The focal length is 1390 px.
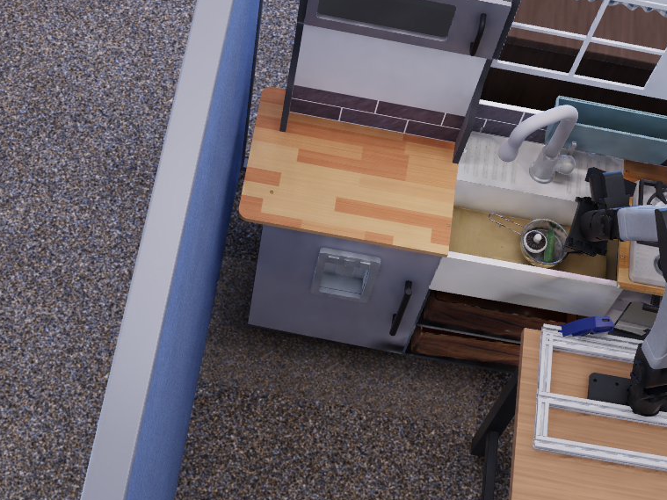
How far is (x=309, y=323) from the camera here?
2.923 m

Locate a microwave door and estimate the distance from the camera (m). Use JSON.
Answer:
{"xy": [378, 18], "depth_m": 2.287}

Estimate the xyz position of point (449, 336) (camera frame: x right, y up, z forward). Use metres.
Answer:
(0.244, -0.183, 2.923)

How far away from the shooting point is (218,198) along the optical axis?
7.830 feet

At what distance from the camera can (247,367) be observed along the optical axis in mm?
2975

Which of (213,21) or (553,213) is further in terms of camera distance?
(553,213)

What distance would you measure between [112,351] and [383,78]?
0.888 metres

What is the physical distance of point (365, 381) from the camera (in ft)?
9.816

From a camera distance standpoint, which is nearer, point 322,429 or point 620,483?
point 620,483

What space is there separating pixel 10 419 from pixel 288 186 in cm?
79.7

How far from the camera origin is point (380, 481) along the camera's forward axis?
2.896 metres

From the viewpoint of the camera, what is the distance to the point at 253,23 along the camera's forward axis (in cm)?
251.7

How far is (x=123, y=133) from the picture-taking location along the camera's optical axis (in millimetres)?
3197

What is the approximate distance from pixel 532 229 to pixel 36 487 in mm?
1117

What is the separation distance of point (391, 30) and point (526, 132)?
1.011 ft

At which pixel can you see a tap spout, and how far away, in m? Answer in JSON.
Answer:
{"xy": [519, 134], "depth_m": 2.423}

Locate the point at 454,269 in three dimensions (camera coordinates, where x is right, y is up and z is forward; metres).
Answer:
(0.227, -0.036, 2.603)

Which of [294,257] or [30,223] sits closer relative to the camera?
[294,257]

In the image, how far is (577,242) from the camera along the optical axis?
256.3 centimetres
